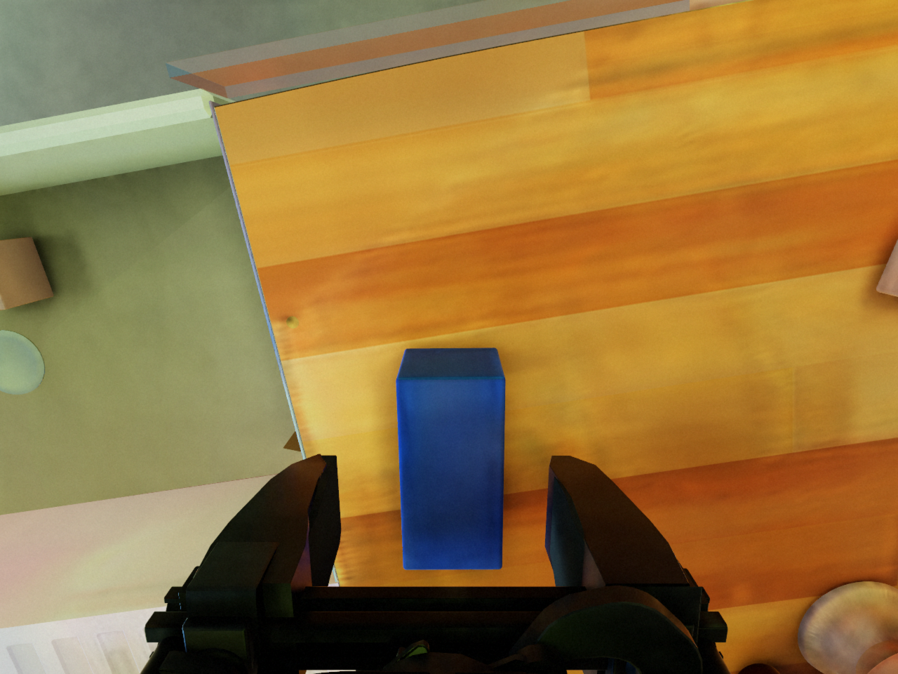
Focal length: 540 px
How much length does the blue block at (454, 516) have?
6.5 centimetres
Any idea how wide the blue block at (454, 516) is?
2.9 centimetres
